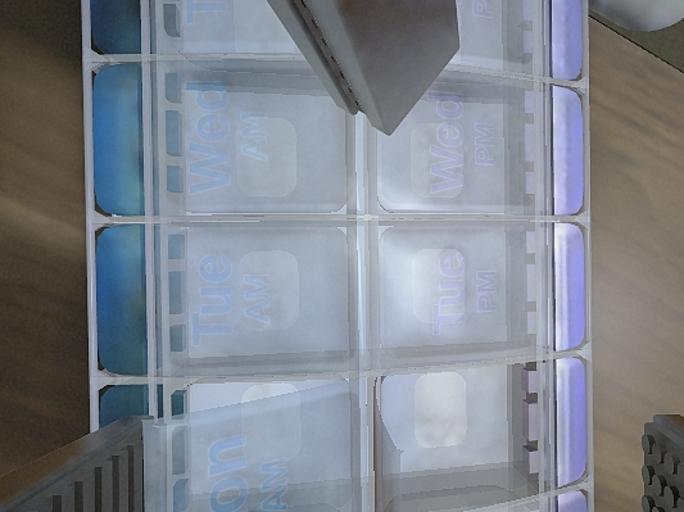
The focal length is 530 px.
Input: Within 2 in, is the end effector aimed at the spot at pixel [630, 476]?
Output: no
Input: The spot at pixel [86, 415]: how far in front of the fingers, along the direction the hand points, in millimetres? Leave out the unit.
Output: 18
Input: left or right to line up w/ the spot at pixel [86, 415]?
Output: left
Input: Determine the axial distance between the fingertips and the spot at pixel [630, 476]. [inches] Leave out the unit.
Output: 1.8
